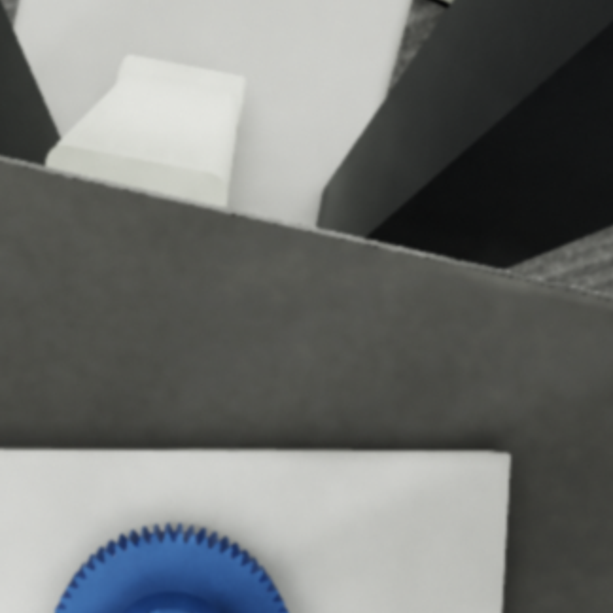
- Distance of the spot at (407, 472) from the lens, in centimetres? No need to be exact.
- about 13 centimeters
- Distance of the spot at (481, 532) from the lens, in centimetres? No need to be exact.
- about 13 centimeters
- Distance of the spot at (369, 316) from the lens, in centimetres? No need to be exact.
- about 14 centimeters
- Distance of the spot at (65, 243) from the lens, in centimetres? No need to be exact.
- about 12 centimeters
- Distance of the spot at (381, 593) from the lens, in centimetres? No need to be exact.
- about 12 centimeters
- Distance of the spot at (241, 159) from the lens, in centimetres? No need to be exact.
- about 70 centimeters
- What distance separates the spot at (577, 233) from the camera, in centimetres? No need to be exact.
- about 45 centimeters
